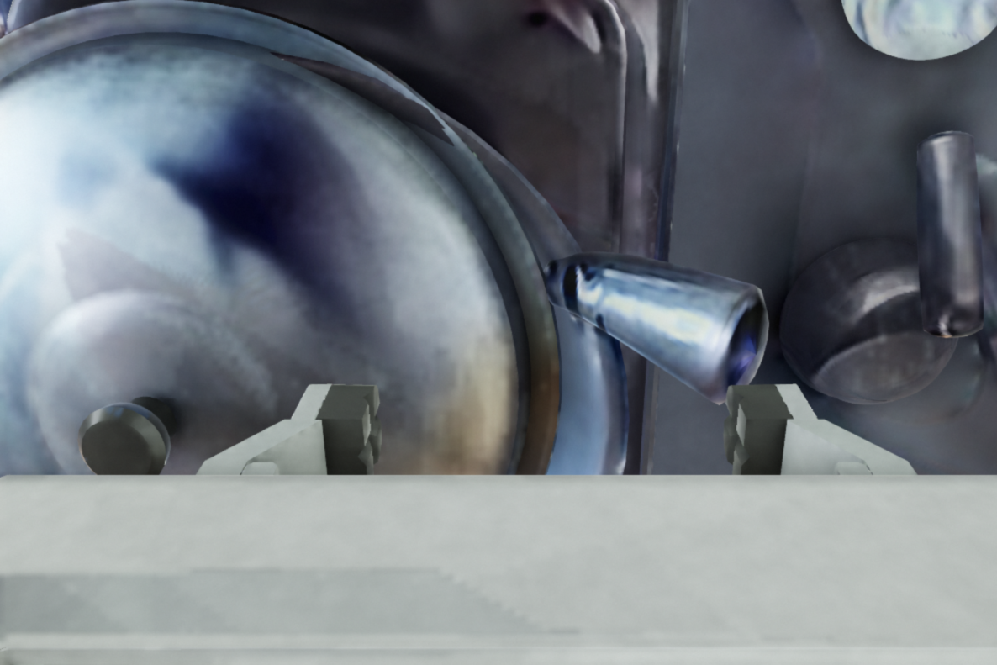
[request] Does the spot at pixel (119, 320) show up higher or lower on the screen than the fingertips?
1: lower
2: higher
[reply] 2
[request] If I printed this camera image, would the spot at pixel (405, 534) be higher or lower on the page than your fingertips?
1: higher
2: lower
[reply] 2
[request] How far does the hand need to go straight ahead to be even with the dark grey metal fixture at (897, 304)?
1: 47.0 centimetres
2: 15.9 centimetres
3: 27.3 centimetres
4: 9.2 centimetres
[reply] 3
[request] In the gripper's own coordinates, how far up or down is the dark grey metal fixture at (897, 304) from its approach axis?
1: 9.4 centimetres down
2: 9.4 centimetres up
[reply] 1
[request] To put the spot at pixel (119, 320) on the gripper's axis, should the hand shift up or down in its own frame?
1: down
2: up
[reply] 1
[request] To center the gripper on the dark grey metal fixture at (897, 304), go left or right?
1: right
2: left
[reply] 1
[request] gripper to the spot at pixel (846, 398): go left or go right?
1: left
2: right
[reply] 2
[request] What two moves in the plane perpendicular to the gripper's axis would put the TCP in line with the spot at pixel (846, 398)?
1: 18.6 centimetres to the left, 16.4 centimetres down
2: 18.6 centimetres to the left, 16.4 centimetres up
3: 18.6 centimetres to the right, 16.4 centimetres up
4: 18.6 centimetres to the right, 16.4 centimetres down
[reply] 4
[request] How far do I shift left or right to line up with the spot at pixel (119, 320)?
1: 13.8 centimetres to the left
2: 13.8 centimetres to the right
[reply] 1
